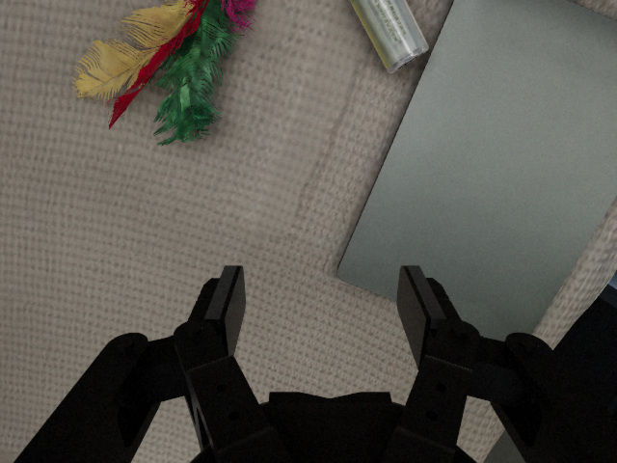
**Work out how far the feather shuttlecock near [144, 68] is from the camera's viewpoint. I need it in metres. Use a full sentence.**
The estimated depth of the feather shuttlecock near [144, 68] from the camera is 0.312 m.

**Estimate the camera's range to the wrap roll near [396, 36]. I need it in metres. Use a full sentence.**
Along the camera's viewing axis, the wrap roll near [396, 36] is 0.322 m out.

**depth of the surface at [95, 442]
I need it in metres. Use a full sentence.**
In this image, the depth of the surface at [95, 442] is roughly 0.092 m.

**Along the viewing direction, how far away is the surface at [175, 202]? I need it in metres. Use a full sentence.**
From the viewpoint of this photo, the surface at [175, 202] is 0.417 m away.

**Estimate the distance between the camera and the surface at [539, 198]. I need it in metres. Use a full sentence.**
The photo places the surface at [539, 198] at a depth of 0.370 m.

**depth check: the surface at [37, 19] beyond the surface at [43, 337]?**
no

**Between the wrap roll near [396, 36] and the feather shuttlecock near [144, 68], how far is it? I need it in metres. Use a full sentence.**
From the feather shuttlecock near [144, 68] to the wrap roll near [396, 36] it is 0.202 m.

